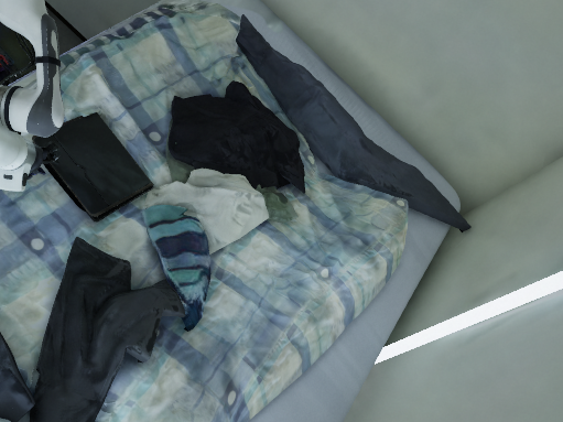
Is the separation between the black clothing at pixel (199, 128) and the camera under 400 cm? Reply YES or NO.
=> YES
What's the camera's distance to the dark blue grey clothing at pixel (337, 133)? Round it. Reply in plain English.
=> The depth is 224 cm.
Distance, the spot at pixel (289, 259) to the black clothing at pixel (199, 128)? Round it. Reply in plain English.
=> Just about 49 cm.
Report the depth value at the white cloth at pixel (236, 213). Round it. Reply in plain English.
=> Approximately 184 cm.
What's the 3D distance the dark blue grey clothing at pixel (337, 133) to the white cloth at pixel (236, 213)? Round it. Reply in plain English.
=> It comes to 59 cm.
Is the spot at pixel (212, 74) or the spot at pixel (172, 250) the nearer one? Reply in plain English.
=> The spot at pixel (172, 250), I think.
